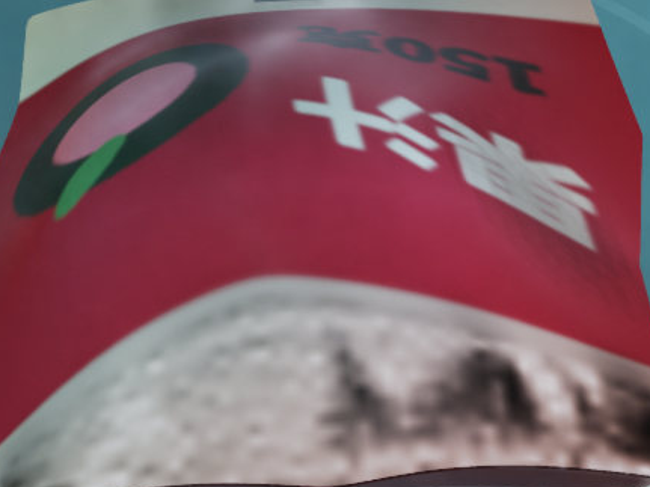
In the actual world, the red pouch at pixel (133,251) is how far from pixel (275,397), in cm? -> Approximately 3.0 cm.
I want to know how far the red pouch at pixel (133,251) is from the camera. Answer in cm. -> It's roughly 57.7 cm from the lens.
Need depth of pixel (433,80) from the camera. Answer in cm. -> 60.7 cm.
